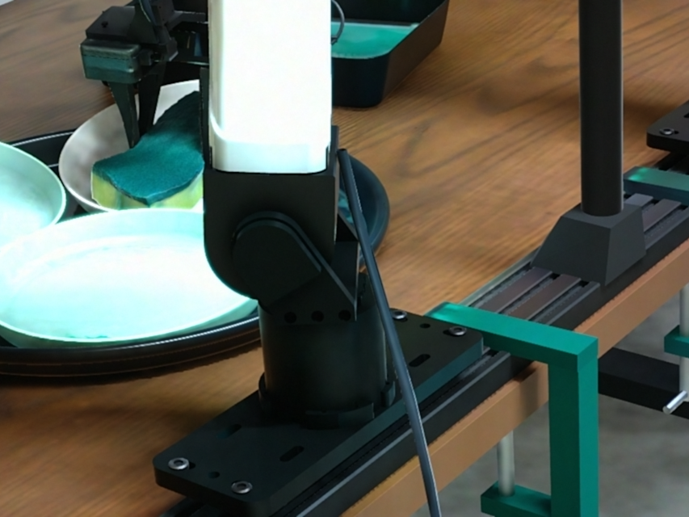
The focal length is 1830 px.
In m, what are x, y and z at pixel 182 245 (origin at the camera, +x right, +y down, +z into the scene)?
(-0.107, -0.009, 1.205)

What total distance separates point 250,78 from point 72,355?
0.27m

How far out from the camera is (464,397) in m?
0.99

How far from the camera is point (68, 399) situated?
104.1 centimetres

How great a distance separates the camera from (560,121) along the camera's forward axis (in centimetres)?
138.5

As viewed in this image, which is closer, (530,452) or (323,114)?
(323,114)

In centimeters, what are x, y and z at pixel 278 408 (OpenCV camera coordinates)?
(-3.3, 7.5, 92.0)

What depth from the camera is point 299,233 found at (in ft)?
2.81

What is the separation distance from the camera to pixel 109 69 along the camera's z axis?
3.876 ft

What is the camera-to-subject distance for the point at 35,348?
1045 millimetres

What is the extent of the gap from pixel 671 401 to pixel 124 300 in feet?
1.26

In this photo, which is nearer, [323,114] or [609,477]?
[323,114]

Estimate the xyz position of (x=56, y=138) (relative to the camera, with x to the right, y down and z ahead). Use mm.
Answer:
(-213, -89, 1353)

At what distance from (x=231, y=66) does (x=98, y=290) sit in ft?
1.13

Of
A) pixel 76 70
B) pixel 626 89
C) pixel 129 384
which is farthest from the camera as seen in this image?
pixel 76 70

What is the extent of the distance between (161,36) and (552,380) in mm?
350

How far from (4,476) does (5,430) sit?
49 millimetres

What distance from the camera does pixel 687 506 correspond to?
7.314 feet

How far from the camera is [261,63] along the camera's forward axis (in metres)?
0.84

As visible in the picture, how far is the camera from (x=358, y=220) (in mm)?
882

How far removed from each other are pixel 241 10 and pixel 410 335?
240mm

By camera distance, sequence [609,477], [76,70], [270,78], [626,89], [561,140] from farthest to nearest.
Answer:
1. [609,477]
2. [76,70]
3. [626,89]
4. [561,140]
5. [270,78]

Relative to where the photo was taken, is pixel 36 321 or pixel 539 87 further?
pixel 539 87
